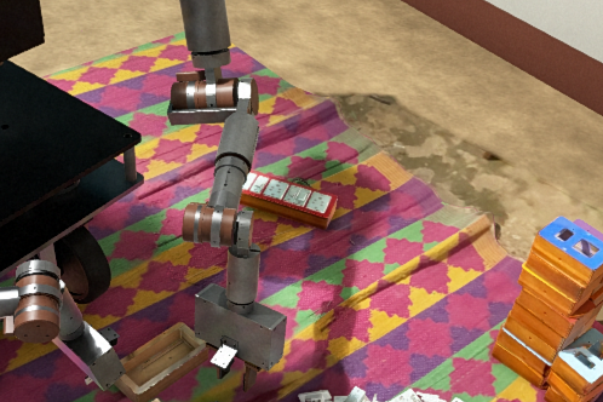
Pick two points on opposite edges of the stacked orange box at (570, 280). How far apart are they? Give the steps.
Real size ≈ 11.9 cm
Edges: (528, 268), (594, 288)
Size in the image = sqrt((594 - 528)^2 + (288 - 268)^2) = 69 px
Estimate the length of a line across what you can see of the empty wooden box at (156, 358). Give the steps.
Real size ≈ 8.9 cm
Edges: (146, 343), (174, 383)
Size in the image = sqrt((174 - 146)^2 + (383 - 343)^2) = 49 px
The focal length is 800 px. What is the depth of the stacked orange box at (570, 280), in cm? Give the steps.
Depth = focal length * real size / size in the image = 800 * 11.9 / 69 = 138.0 cm
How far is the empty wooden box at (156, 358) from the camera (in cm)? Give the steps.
Depth = focal length * real size / size in the image = 800 * 8.9 / 49 = 145.3 cm
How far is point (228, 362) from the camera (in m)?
1.25
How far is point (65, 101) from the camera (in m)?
1.38
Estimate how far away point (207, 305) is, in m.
1.26
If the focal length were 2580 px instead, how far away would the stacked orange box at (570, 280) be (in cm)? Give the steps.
Depth = focal length * real size / size in the image = 2580 * 11.9 / 69 = 445.0 cm
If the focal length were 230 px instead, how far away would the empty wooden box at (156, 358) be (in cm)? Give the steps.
Depth = focal length * real size / size in the image = 230 * 8.9 / 49 = 41.8 cm
